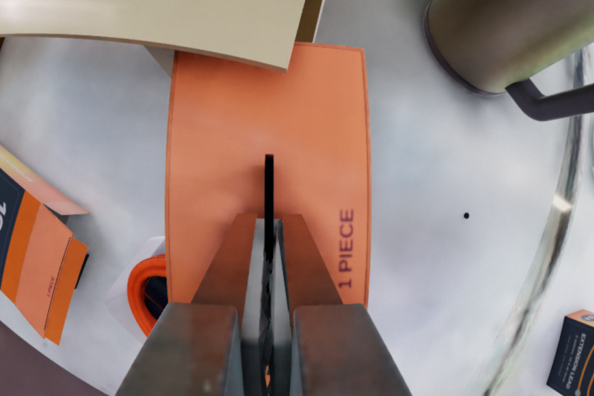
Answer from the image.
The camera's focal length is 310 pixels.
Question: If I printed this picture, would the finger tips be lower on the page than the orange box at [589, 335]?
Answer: no

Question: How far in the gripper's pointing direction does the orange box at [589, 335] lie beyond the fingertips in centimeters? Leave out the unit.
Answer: 8

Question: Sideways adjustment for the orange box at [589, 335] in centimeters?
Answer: right: 39

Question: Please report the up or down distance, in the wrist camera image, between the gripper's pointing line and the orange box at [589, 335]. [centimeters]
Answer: down: 19

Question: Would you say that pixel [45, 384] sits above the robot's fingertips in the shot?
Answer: no

